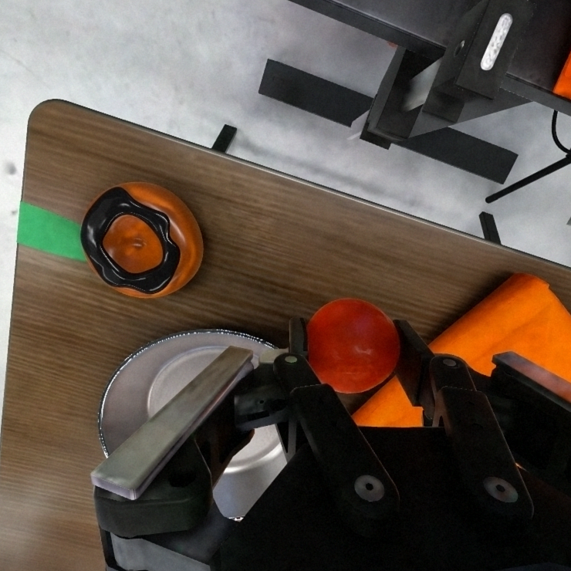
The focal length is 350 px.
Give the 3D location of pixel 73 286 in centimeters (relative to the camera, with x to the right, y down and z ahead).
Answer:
(-12.4, 0.1, 20.7)

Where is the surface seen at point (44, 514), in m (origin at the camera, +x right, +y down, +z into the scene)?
(-0.178, 0.169, 0.261)

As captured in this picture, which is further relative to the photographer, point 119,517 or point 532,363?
point 532,363

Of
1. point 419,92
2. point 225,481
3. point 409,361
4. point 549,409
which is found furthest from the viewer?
point 225,481

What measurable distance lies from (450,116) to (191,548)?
179mm

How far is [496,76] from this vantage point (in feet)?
0.430

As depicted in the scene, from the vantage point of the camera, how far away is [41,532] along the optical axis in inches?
10.49

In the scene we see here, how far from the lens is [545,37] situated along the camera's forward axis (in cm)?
16.5

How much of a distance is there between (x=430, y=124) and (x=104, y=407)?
63.6 cm

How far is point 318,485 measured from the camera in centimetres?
7.6

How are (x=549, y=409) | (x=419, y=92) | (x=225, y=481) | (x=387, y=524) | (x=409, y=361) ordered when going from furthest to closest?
(x=225, y=481) → (x=419, y=92) → (x=409, y=361) → (x=549, y=409) → (x=387, y=524)

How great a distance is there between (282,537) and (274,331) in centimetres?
15.2

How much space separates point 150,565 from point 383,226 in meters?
0.175

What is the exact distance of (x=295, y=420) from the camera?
0.318 ft

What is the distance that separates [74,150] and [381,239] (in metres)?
0.171

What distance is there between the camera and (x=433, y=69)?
0.583ft

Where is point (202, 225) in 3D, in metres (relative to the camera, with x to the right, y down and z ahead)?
(-0.046, -0.033, 0.197)

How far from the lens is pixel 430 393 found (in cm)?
12.5

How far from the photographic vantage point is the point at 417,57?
8.26 inches

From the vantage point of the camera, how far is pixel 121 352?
22.0 cm

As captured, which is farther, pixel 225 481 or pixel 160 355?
pixel 225 481

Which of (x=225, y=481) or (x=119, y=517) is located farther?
(x=225, y=481)

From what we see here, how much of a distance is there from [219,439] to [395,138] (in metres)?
0.213
